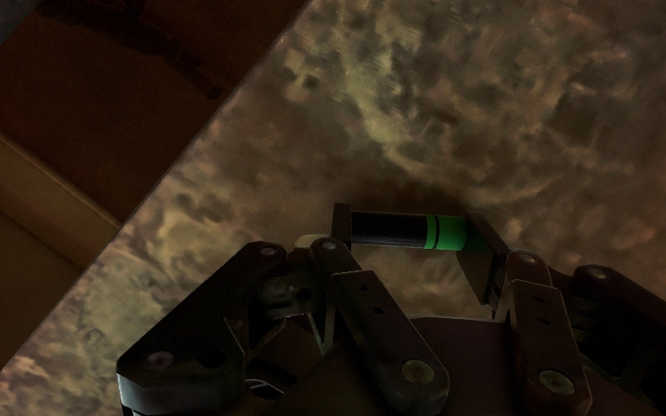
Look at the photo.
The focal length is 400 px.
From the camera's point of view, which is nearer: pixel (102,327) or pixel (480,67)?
pixel (480,67)
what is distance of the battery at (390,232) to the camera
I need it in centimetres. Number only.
16.1
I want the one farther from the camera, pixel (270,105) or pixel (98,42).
pixel (98,42)
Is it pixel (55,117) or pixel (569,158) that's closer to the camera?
pixel (569,158)
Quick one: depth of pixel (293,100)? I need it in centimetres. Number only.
16.2
